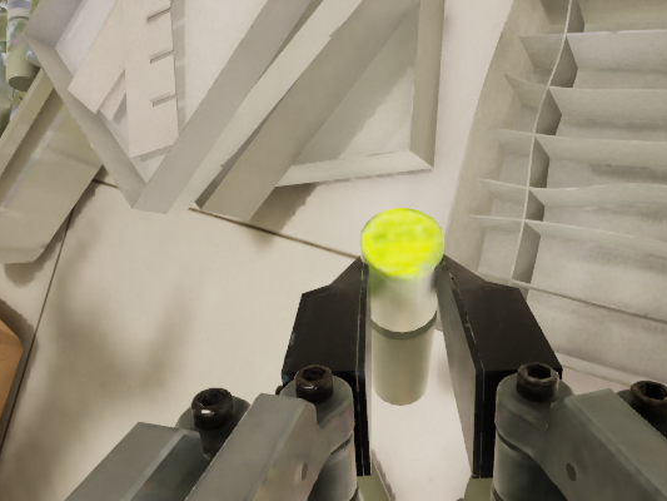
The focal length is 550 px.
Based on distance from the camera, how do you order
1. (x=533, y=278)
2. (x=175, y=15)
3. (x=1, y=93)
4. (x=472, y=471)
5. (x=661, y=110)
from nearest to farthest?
(x=472, y=471) → (x=661, y=110) → (x=533, y=278) → (x=175, y=15) → (x=1, y=93)

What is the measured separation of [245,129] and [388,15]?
8.4 cm

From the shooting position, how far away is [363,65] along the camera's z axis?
26.1 cm

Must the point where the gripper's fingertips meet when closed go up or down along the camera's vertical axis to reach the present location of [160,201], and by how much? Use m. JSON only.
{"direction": "up", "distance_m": 0.025}

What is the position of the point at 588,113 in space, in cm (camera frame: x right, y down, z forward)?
(10.9, -5.8, 22.7)

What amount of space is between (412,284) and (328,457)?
5.8 cm

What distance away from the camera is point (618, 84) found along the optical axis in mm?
228

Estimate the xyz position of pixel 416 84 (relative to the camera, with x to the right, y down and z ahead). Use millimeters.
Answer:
(38, -77, 251)

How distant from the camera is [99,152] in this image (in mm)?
252

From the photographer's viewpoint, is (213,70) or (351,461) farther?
(213,70)

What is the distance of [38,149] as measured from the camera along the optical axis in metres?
0.369

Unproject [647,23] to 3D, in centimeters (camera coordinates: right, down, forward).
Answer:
(13.4, -9.7, 22.6)

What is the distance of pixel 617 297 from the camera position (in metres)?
0.216

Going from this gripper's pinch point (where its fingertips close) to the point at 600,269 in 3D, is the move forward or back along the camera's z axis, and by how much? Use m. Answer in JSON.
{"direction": "forward", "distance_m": 0.083}

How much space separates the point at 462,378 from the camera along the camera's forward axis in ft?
0.303

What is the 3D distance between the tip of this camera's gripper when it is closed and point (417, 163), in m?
0.136

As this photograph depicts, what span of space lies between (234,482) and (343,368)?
32 millimetres

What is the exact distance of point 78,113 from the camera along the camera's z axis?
0.270 m

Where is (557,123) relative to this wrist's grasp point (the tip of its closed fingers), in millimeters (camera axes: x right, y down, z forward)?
(82, -60, 99)

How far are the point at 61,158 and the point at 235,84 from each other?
220 mm

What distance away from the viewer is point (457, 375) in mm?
99

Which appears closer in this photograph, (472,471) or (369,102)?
(472,471)

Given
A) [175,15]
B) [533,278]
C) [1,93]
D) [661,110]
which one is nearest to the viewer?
[661,110]

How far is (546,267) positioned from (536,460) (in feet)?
0.593

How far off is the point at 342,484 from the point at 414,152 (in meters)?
0.195

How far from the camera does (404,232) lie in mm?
126

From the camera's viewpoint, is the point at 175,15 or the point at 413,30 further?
the point at 413,30
